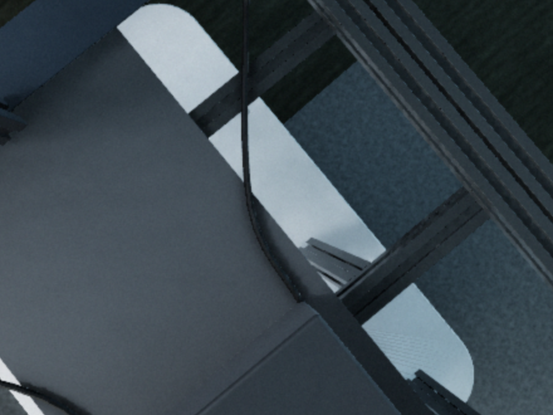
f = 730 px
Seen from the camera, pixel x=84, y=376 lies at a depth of 0.66 meters.
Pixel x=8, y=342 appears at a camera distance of 0.65 meters.
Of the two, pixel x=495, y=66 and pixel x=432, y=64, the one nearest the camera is pixel x=432, y=64.
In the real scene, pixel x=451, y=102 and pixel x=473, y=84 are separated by 0.02 meters, point to point.
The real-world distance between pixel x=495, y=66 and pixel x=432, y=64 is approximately 0.92 meters.
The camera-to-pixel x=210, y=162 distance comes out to 0.67 meters.
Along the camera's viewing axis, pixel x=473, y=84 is 0.68 meters out.
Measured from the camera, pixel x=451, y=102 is 0.68 meters away.
